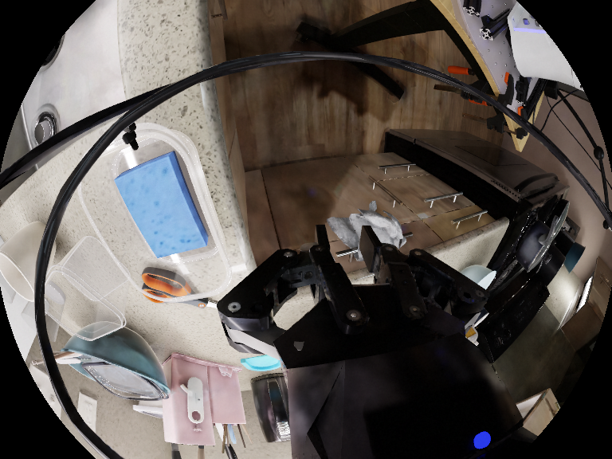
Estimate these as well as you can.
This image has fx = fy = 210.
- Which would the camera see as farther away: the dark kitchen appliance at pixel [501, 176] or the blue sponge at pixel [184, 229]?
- the dark kitchen appliance
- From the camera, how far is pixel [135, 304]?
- 27.8 centimetres
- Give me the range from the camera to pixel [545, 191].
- 45.9 centimetres
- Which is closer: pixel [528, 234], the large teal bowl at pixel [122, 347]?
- the large teal bowl at pixel [122, 347]
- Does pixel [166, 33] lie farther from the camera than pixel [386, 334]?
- yep
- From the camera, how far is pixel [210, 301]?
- 30.9 centimetres
